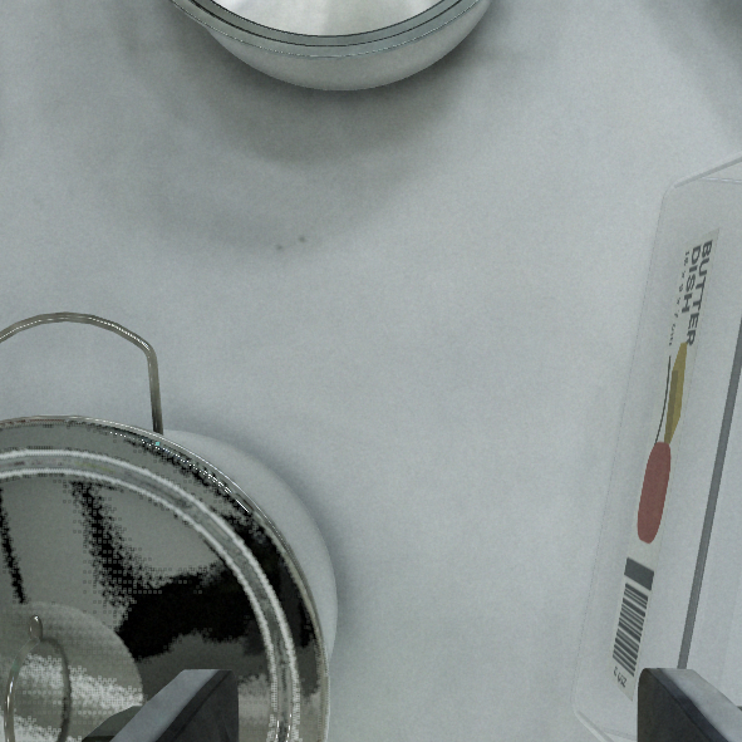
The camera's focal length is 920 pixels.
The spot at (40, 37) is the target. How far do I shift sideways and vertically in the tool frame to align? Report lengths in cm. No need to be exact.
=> 10 to the left, 14 up
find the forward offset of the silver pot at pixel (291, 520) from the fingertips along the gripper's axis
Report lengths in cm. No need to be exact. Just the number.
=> 8
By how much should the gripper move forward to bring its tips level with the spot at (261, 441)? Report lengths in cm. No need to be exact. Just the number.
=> 11
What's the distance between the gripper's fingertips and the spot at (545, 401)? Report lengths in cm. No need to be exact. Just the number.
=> 12
